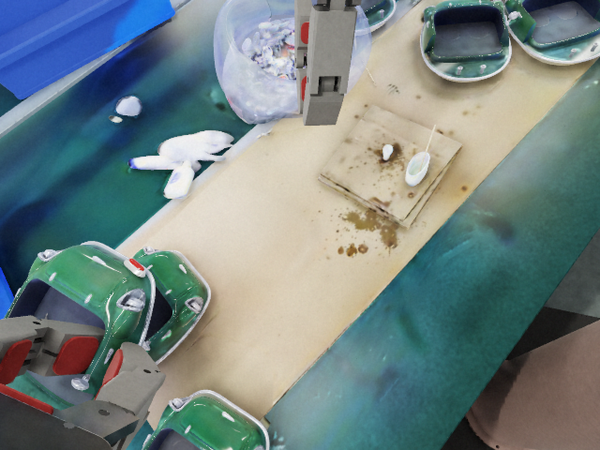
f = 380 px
Which sits closer to the camera, the white gloves seen at column 191, row 145 or the spot at column 8, row 411, in this frame?
1. the spot at column 8, row 411
2. the white gloves seen at column 191, row 145
1
hey which is further back, the white bottle seen at column 172, row 190 or the spot at column 450, row 236
1. the white bottle seen at column 172, row 190
2. the spot at column 450, row 236
1
How far is the white glue dish seen at column 415, row 163 from where the picture was taken?
1. 559 millimetres
2. 1199 millimetres
1
Taking 960 millimetres as the threshold, is the spot at column 361, row 393 beyond it from the camera?
1. No
2. Yes
1
the camera and the spot at column 474, row 187 less than 300 millimetres apart?
1. Yes
2. No
2
Does the spot at column 112, row 21 lie farther from the camera than the spot at column 54, row 427?
1. No
2. Yes
2
Estimate the true distance between the spot at column 112, row 21 and the white gloves seen at column 191, row 145.
1. 728 millimetres
2. 1419 millimetres
3. 373 millimetres
3
